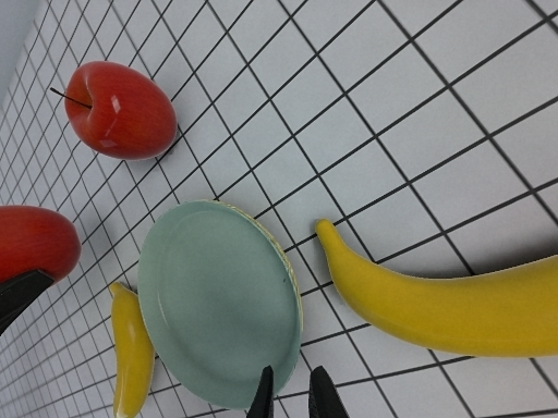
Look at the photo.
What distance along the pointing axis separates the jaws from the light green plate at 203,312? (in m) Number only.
0.093
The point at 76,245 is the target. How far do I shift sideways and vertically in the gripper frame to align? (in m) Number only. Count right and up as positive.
(-0.197, 0.048)
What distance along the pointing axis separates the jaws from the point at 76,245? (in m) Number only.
0.087
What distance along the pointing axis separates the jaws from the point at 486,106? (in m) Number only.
0.029
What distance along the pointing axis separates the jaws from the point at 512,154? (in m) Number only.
0.022
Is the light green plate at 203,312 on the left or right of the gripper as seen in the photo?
left
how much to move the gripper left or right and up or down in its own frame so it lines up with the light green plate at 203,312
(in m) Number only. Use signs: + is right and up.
(-0.083, -0.026)
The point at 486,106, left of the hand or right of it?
right
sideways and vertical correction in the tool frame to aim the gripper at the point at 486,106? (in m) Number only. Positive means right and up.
(0.119, 0.153)
